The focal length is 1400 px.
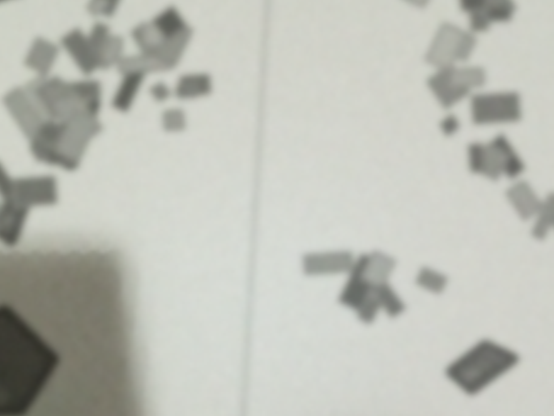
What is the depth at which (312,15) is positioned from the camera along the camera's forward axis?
0.370 feet

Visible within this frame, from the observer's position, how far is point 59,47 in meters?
0.113

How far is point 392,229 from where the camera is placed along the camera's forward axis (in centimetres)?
11.2

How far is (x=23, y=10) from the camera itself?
0.371ft

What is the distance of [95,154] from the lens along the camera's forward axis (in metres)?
0.113

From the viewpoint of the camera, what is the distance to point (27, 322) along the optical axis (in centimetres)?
11.2

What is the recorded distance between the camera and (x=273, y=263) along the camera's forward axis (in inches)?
4.42

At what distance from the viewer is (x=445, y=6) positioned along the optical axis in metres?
0.113

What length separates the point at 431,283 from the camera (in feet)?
0.368

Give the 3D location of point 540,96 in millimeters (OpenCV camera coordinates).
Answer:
(21, -9, 113)
